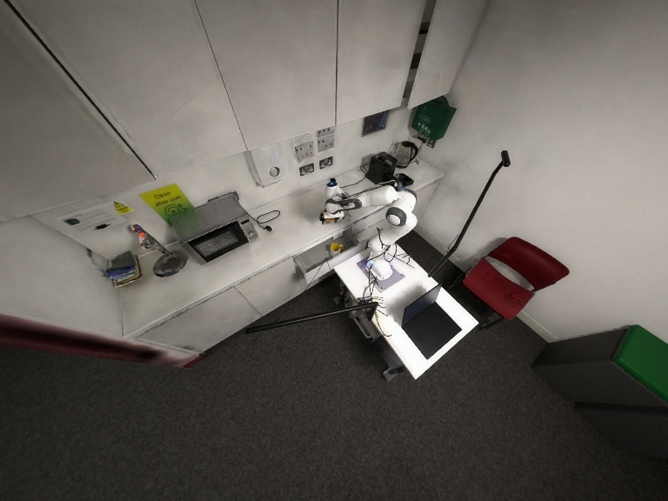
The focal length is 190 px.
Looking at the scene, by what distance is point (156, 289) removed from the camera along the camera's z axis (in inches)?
49.98

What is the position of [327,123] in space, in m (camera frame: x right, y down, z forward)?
(-0.042, -0.812, 1.230)

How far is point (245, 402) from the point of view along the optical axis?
1648 millimetres

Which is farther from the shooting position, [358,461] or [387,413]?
[387,413]

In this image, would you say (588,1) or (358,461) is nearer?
(588,1)

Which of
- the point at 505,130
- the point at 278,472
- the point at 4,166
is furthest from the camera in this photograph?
the point at 505,130

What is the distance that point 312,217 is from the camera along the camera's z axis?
167.2 cm

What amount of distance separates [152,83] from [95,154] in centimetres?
35.6

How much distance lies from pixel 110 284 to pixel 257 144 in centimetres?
127.3

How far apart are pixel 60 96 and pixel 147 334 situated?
1198 mm

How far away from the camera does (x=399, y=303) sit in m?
1.391

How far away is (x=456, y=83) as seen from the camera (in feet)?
5.357

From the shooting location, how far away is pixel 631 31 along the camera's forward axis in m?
0.965

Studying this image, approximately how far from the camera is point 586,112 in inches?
46.29

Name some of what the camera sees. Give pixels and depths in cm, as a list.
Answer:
- cabinet door [364, 36]: 101.5 cm

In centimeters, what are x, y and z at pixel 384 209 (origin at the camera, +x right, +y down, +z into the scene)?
(48.9, -39.7, 185.5)

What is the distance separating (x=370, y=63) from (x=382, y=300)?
148.0cm

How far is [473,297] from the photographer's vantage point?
222.4cm
